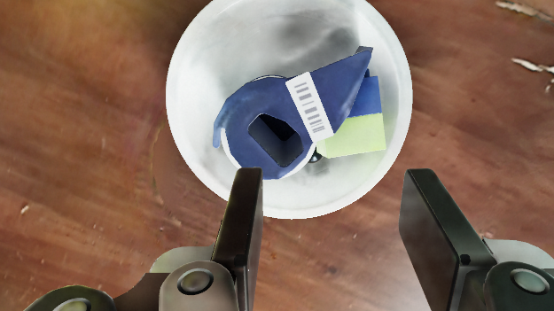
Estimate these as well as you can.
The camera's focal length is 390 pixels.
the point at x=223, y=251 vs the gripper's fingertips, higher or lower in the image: Lower.
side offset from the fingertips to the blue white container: Left 0.016 m.
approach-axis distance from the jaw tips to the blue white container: 0.088 m.
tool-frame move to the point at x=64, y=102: Left 0.158 m, then down 0.025 m, then forward 0.146 m.
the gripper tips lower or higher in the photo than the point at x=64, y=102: Lower.
